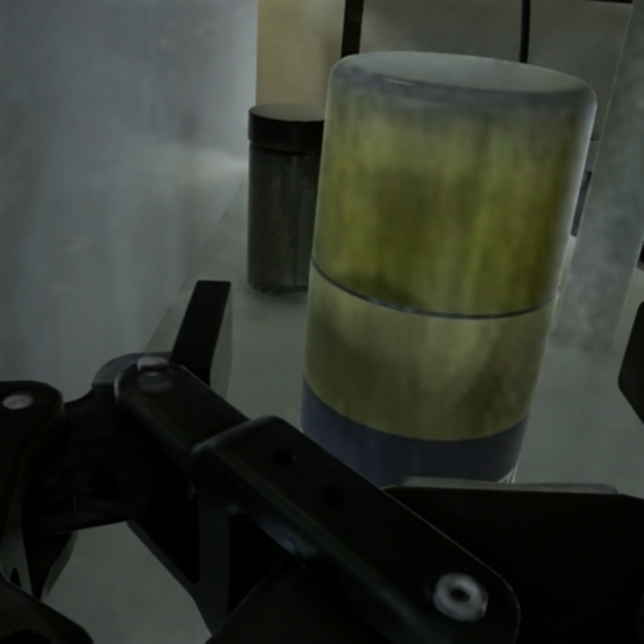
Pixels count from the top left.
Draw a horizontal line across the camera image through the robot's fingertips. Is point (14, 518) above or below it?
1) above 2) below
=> 2
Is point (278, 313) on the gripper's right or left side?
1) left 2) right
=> 1
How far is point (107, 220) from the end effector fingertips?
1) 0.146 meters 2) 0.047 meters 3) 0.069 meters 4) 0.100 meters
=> 1
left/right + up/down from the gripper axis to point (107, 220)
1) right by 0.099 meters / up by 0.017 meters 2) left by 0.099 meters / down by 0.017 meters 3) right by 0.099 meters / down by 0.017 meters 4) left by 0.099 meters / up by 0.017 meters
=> 2
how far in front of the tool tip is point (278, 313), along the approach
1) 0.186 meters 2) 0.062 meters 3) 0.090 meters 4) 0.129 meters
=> 1
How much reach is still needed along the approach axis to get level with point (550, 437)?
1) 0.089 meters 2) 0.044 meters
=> 1
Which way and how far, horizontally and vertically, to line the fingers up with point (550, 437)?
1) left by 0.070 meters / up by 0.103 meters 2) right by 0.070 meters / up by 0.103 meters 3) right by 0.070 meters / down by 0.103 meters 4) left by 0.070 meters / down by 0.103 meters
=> 3
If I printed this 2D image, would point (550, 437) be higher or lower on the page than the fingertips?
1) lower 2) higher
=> 1
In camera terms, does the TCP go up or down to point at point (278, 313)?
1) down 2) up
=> 1
